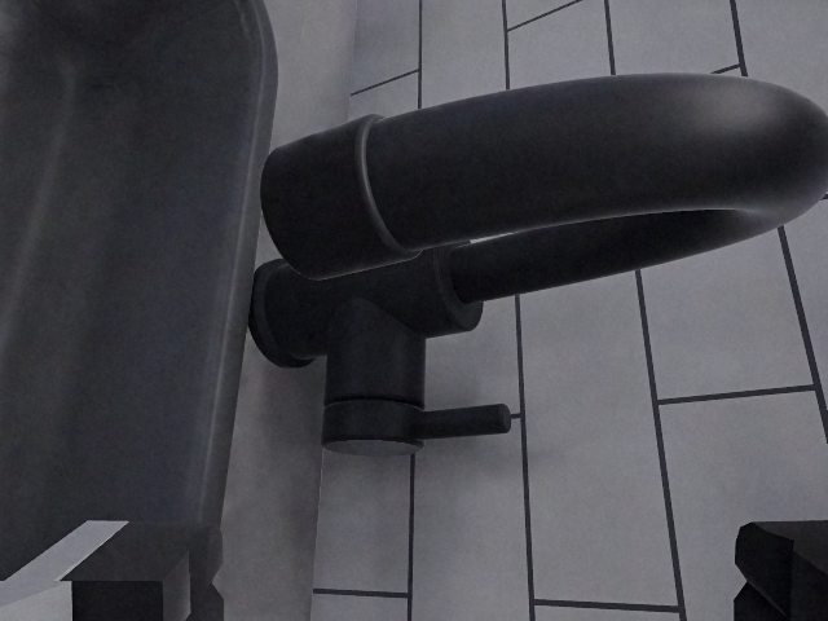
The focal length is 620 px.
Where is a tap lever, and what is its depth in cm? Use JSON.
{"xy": [347, 431], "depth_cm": 15.9}
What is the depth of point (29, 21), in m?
0.209
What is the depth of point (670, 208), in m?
0.075
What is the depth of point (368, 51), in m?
0.275
